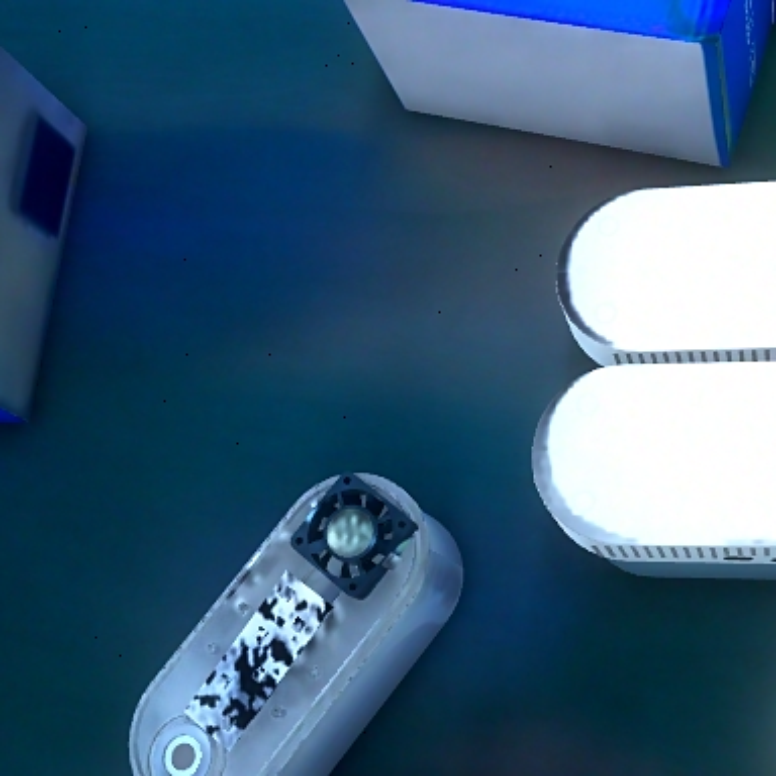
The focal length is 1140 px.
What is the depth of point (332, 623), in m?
0.461
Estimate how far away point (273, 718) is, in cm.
45.3
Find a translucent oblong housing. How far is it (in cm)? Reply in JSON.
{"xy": [395, 576], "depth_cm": 46.1}
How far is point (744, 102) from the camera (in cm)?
55.0
